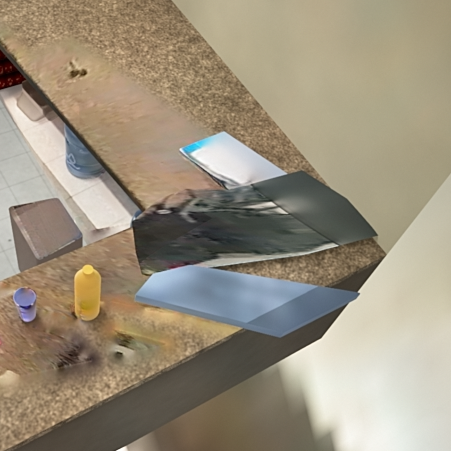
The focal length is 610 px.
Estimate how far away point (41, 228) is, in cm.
298.0
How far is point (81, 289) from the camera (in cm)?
218.6
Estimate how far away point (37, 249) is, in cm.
291.7
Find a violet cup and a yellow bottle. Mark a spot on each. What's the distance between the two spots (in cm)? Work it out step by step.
Violet cup: at (28, 302), depth ≈ 234.4 cm
Yellow bottle: at (90, 282), depth ≈ 217.6 cm
Offset across the image ≈ 27.3 cm
Depth offset = 234.4 - 217.6 = 16.8 cm
Straight-line distance = sqrt(offset across the image^2 + depth offset^2) = sqrt(27.3^2 + 16.8^2) = 32.1 cm
